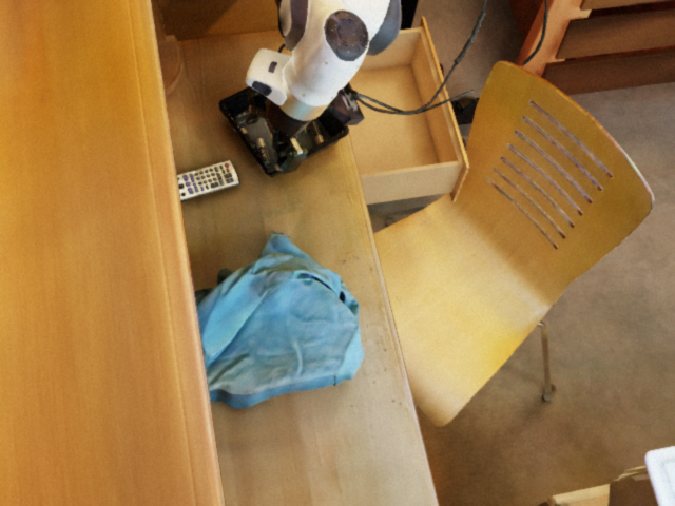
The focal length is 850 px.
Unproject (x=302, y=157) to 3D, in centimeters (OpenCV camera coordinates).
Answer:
(-5.7, -15.4, 137.3)

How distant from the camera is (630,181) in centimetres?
155.4

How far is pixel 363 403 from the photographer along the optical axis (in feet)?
4.536

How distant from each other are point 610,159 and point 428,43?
0.439 metres

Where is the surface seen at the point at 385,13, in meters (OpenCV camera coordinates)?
(0.071, -0.354, 1.257)

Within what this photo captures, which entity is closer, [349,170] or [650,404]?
[349,170]

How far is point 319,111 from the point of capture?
1288 mm

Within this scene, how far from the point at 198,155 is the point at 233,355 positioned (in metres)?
0.407

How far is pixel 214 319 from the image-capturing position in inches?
52.73

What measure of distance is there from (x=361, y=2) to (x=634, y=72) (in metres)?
1.533

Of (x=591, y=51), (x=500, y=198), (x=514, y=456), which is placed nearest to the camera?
(x=500, y=198)

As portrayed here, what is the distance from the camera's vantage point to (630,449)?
7.179 ft

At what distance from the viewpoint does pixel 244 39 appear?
64.99 inches

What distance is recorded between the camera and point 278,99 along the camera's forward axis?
1276mm

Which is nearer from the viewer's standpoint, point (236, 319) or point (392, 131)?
point (236, 319)

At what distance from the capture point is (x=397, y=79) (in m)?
1.842

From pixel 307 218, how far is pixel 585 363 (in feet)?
3.629

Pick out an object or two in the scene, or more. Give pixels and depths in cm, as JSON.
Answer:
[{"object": "wooden chair", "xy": [448, 260], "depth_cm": 189.9}, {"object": "blue cloth", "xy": [306, 308], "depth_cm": 133.9}, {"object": "grey remote control", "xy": [224, 180], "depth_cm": 150.7}]
